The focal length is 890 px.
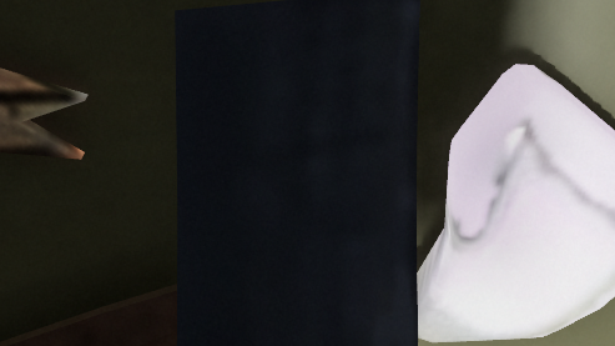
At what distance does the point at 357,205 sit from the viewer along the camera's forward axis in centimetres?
9.7

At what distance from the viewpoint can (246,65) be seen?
9.6 cm

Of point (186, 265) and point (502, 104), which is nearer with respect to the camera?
point (186, 265)

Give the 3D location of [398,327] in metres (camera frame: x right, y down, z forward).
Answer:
(0.010, 0.017, 0.098)

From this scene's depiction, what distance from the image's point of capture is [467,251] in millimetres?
160

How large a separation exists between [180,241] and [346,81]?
0.025m

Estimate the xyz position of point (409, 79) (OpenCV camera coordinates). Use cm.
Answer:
(1.1, -1.0, 9.6)

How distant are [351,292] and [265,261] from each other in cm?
1.0

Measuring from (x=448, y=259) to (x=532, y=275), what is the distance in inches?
0.61

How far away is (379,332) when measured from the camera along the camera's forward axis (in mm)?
98

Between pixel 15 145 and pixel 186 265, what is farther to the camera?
pixel 15 145

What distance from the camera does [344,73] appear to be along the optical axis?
0.096m

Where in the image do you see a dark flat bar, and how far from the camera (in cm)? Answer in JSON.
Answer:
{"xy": [343, 166], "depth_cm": 9.6}

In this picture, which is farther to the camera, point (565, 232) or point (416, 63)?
point (565, 232)

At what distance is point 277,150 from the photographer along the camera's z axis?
0.315 ft

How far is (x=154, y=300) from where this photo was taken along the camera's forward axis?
0.172 m

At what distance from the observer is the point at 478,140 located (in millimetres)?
152
